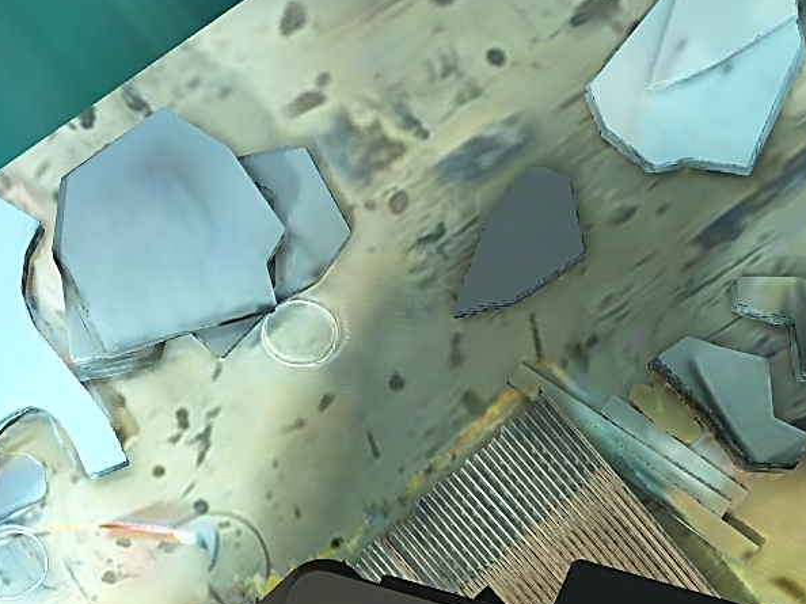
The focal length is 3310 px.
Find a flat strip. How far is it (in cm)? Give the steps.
Pixel: (702, 506)
Opposite edges: (520, 363), (724, 514)
Size in pixels = √((724 − 520)² + (514 − 363)²) = 254 px
Actual size ≈ 17.2 cm
Depth = focal length × actual size ÷ size in pixels = 3310 × 17.2 ÷ 254 = 224.1 cm
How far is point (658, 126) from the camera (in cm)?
231.5
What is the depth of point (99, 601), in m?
2.185
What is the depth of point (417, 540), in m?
2.194
